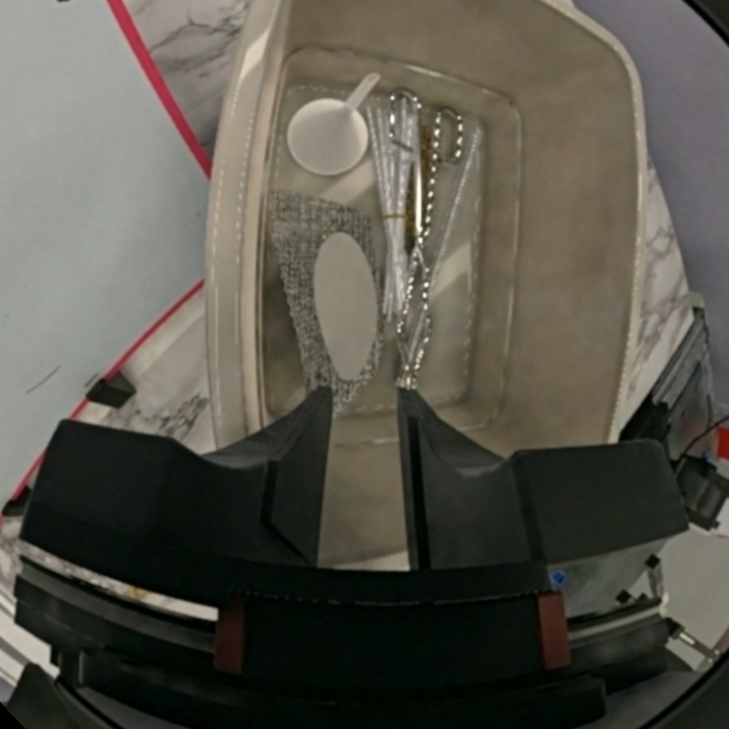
> Farther one, the spot at pixel 700,465 or the silver metal utensil at 423,253?
spot at pixel 700,465
> Find the distance between the white utensil at 339,127 and the camera. I need it in cm.
19.6
> So which is further, the spot at pixel 227,32 or the spot at pixel 673,145?
spot at pixel 673,145
> Which of the spot at pixel 711,208 and the spot at pixel 271,169 is at the front, depth-wise?
spot at pixel 271,169
> Depth to the grey wire gauze at 349,263, please. I need it in cm.
20.8
> What's the depth to the spot at pixel 429,357? I need it in cm.
29.9
> Distance of the spot at pixel 172,76 from camera < 15 centimeters? Write 1 for yes and 0 for no.
0
